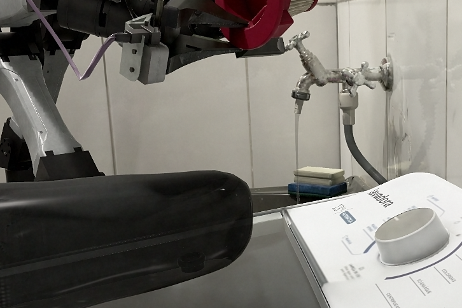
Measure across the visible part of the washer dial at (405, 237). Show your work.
Physical size ≈ 5.5 cm
Edge pixels: (378, 249), (442, 223)
Size in the image = sqrt((442 - 378)^2 + (249 - 223)^2) = 69 px
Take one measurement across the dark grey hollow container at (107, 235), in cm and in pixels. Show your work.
Physical size ≈ 11.1 cm
Edge pixels: (104, 175), (111, 300)
Size in the image = sqrt((111 - 104)^2 + (300 - 175)^2) = 125 px
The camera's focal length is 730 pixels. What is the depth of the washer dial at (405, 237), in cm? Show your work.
Depth = focal length * physical size / size in the image = 730 * 5.5 / 69 = 58.2 cm
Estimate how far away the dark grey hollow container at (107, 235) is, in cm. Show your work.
Depth = focal length * physical size / size in the image = 730 * 11.1 / 125 = 64.8 cm
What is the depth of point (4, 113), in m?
1.597
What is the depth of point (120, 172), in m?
1.657
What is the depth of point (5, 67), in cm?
103.1
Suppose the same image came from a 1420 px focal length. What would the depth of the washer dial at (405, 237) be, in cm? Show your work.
Depth = focal length * physical size / size in the image = 1420 * 5.5 / 69 = 113.2 cm
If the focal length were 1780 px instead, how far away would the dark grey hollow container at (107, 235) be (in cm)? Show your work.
Depth = focal length * physical size / size in the image = 1780 * 11.1 / 125 = 158.1 cm
